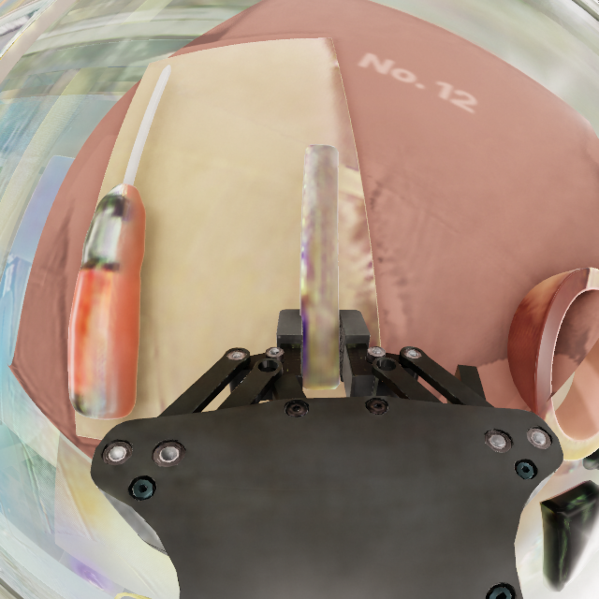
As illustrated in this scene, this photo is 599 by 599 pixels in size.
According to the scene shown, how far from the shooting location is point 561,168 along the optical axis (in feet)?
0.476

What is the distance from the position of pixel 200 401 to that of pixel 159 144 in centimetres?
15.7

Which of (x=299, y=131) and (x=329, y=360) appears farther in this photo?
(x=299, y=131)

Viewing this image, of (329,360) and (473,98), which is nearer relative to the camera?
(329,360)

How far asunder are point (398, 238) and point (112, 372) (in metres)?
0.150

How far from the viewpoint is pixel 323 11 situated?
172 mm

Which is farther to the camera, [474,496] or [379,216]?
[379,216]

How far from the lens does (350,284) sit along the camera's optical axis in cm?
14.4

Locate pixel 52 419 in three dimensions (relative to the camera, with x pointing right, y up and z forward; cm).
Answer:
(-15.2, -7.4, 13.6)

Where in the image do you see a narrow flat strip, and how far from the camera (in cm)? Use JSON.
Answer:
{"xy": [315, 328], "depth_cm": 9.9}

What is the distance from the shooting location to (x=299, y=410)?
5.7cm

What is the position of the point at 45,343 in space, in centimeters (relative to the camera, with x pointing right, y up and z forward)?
(-15.5, -2.7, 14.1)

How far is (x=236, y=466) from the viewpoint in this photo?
0.044 meters

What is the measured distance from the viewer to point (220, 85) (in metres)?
0.158

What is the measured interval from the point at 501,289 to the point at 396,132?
107 millimetres

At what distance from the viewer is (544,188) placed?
5.69 inches

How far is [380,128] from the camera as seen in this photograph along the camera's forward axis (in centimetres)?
15.7

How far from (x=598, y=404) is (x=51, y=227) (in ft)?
1.163
